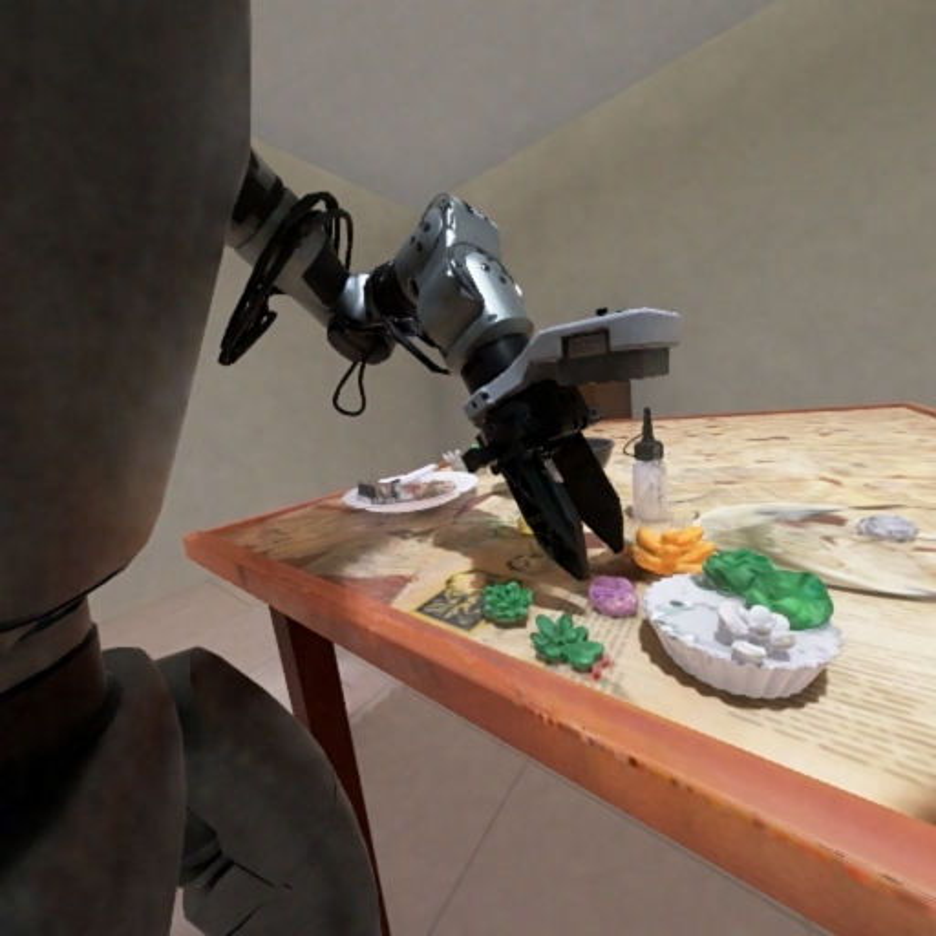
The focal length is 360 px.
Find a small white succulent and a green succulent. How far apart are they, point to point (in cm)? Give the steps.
Small white succulent: pixel (746, 633), depth ~ 13.3 cm
Green succulent: pixel (567, 648), depth ~ 16.8 cm
Offset in the image plane ~ 6.0 cm
Depth offset = 16.8 - 13.3 = 3.5 cm
Total distance = sqrt(offset in the image plane**2 + depth offset**2) = sqrt(6.0**2 + 3.5**2) = 6.9 cm
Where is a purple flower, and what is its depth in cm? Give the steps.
Pixel: (609, 602)
Edges: (614, 577), (614, 613)
Apparent size = 613 - 577 = 36 px
Physical size ~ 2.0 cm
Distance = focal length * physical size / apparent size = 360 * 2.0 / 36 = 20.0 cm
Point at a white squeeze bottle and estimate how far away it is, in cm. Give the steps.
Pixel: (644, 494)
Edges: (649, 460), (649, 521)
Apparent size = 521 - 460 = 61 px
Physical size ~ 5.3 cm
Distance = focal length * physical size / apparent size = 360 * 5.3 / 61 = 31.3 cm
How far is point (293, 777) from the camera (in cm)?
25.2
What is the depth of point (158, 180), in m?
0.09
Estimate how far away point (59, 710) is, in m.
0.12
